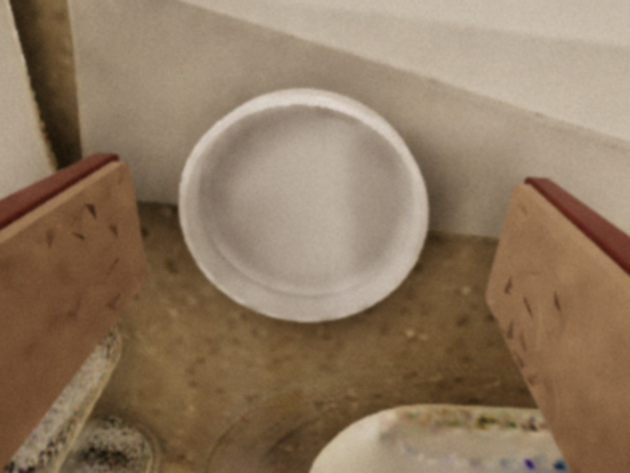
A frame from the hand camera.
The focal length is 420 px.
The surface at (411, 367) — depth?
10.2 cm.
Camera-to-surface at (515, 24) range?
6.3 cm.
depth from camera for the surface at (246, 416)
11.3 cm.
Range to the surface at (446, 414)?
9.5 cm.
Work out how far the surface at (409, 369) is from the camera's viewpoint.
10.2 cm.
